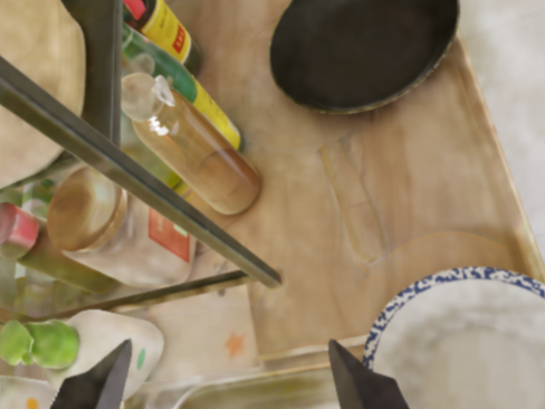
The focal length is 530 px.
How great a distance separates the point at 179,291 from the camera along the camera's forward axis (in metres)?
0.566

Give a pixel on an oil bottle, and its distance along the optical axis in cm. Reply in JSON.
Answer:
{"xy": [194, 141], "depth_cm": 51.6}

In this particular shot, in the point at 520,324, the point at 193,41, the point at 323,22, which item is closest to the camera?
the point at 520,324

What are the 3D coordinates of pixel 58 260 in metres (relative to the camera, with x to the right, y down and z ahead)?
(-0.240, 0.063, 0.570)

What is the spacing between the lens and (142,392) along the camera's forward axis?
62.3 centimetres

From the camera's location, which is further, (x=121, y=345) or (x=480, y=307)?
(x=480, y=307)

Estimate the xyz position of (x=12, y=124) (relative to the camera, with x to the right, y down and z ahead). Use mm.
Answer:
(-154, -47, 303)

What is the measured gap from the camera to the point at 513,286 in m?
0.448

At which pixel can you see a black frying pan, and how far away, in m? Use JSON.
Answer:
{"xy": [370, 43], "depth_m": 0.659}

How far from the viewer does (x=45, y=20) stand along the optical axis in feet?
1.071

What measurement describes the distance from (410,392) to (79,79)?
0.379 m

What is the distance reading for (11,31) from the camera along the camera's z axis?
0.304m

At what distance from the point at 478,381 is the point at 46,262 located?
1.464 ft

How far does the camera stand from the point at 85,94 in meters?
0.354

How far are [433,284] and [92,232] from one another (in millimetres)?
323

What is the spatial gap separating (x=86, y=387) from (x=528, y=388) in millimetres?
420

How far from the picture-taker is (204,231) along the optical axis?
1.397ft

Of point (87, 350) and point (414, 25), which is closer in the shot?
point (87, 350)

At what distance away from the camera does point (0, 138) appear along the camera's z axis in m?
0.305
